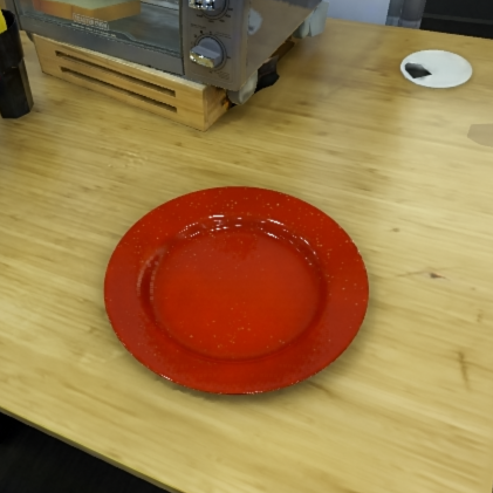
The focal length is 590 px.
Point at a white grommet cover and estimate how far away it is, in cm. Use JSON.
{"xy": [456, 67], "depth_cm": 80.6}
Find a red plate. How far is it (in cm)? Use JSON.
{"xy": [211, 293], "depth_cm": 60.1}
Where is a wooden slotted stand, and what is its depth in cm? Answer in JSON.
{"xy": [206, 108], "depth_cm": 75.2}
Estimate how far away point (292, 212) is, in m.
0.639
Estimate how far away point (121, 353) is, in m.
0.570
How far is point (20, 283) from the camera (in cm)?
64.0
